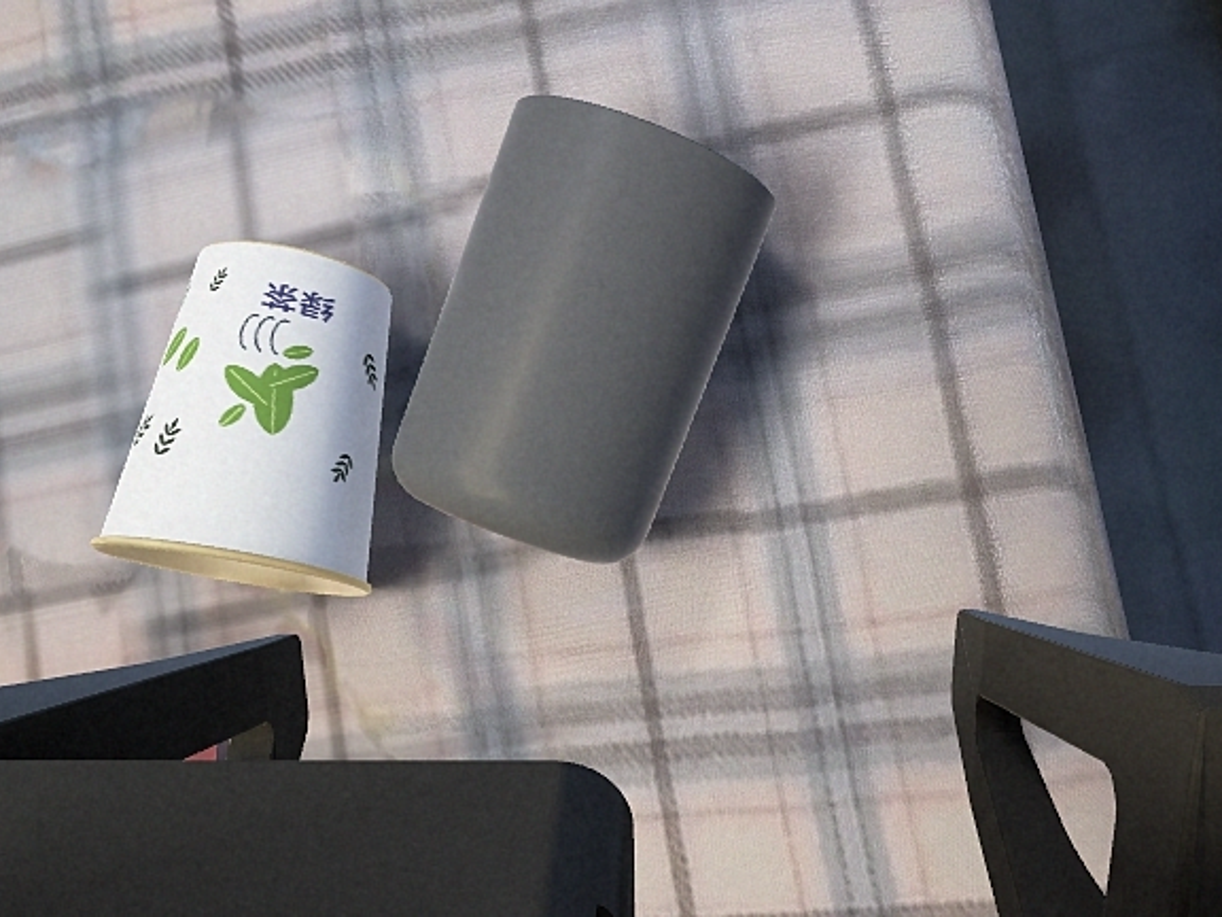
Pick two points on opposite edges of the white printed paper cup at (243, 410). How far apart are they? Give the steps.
Actual size ≈ 5.9 cm
Edges: (150, 395), (379, 433)
Size in the image = √((379 − 150)² + (433 − 395)²) = 232 px
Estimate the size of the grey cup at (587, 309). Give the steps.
Actual size ≈ 10.3 cm
Edges: (503, 536), (657, 125)
Size in the image = √((657 − 503)² + (536 − 125)²) = 439 px
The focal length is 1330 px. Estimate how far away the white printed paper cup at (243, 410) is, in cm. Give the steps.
Depth = focal length × actual size ÷ size in the image = 1330 × 5.9 ÷ 232 = 33.8 cm
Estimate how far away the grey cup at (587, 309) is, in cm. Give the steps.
Depth = focal length × actual size ÷ size in the image = 1330 × 10.3 ÷ 439 = 31.2 cm
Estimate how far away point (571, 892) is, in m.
0.088
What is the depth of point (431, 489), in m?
0.319
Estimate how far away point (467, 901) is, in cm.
8.7
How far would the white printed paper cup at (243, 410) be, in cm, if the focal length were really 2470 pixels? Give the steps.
Depth = focal length × actual size ÷ size in the image = 2470 × 5.9 ÷ 232 = 62.8 cm
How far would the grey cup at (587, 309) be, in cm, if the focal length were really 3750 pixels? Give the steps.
Depth = focal length × actual size ÷ size in the image = 3750 × 10.3 ÷ 439 = 88.0 cm
